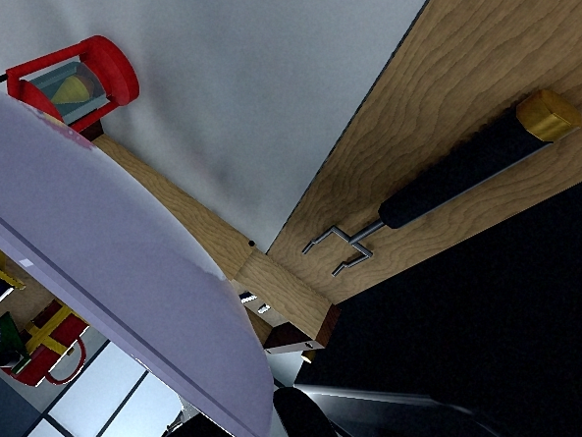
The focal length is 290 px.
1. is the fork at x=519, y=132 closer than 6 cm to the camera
no
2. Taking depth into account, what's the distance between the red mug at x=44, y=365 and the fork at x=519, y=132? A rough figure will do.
around 57 cm
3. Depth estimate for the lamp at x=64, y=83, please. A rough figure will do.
around 19 cm
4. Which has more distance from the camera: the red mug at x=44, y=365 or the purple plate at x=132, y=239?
the red mug
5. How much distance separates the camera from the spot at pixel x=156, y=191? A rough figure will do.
around 31 cm
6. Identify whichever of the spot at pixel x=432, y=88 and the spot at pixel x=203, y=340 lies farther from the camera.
the spot at pixel x=432, y=88
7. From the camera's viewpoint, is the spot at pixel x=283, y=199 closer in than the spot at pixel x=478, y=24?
no
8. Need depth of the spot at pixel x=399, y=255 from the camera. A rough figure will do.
around 23 cm
